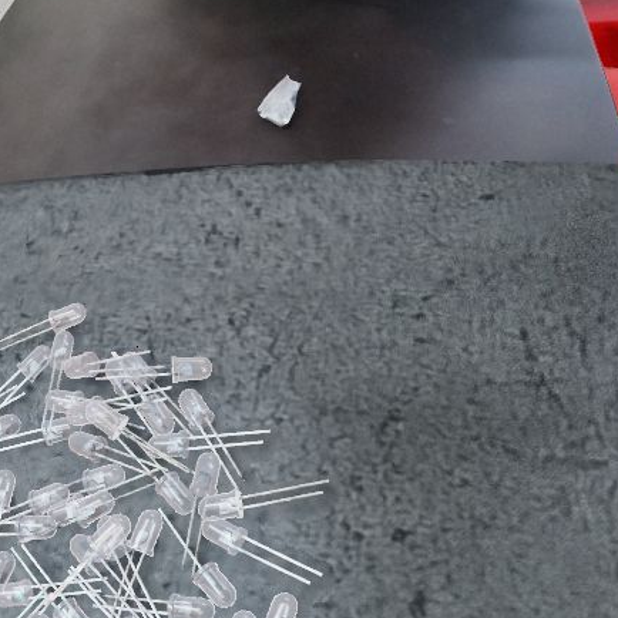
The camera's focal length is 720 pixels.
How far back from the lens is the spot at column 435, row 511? 134 mm
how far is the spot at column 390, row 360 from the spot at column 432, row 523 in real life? 37 mm
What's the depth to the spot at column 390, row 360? 155 mm
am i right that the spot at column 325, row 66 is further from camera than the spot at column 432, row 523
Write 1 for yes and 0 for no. 1
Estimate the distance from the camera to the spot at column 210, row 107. 228 mm
